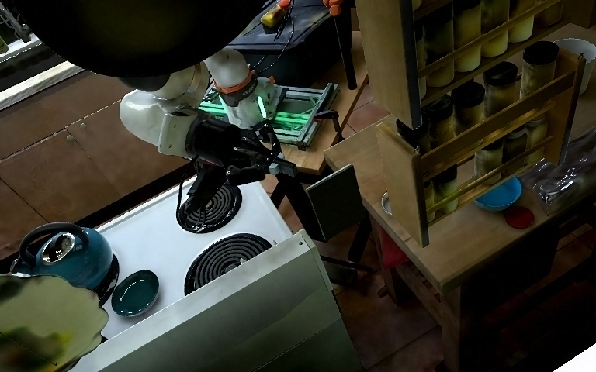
farther from camera: the blue kettle at <77, 270> or the cabinet door at <67, 151>? Reply in plain English.
The cabinet door is the more distant one.
Which is farther from the spot the photo was taken from, the dark teal small dish at <140, 288> or the point at <39, 316>? Reply in plain English.
The dark teal small dish at <140, 288>, it's more distant.
What distance separates the red lid at <513, 218> from the camera, in m? Reply in plain English.
Close to 1.01 meters.
What's the z-distance of the point at <213, 105> from the camera, in m? Reply in plain English.
About 1.60 meters from the camera.
From this vantage point, how far off is the dark rectangular panel at <334, 192>, in m? Reply in plain English.
Around 0.61 meters.
Can you tell how far the point at <429, 339> is from the camera, in m? Reply in plain English.
About 1.76 meters.
